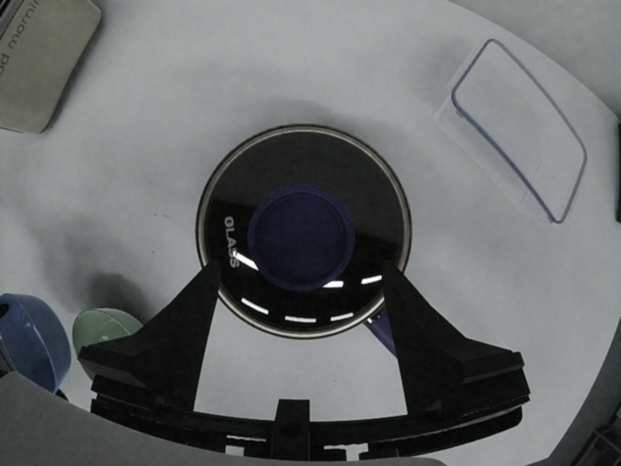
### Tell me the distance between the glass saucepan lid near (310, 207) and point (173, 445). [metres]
0.145 metres.

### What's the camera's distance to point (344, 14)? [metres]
0.279 metres.

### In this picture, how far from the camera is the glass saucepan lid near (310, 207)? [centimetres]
15.9 centimetres.

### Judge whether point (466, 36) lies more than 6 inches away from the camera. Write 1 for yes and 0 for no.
1

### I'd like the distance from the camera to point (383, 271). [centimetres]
14.0 centimetres.

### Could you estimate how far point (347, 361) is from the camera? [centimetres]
31.1 centimetres.

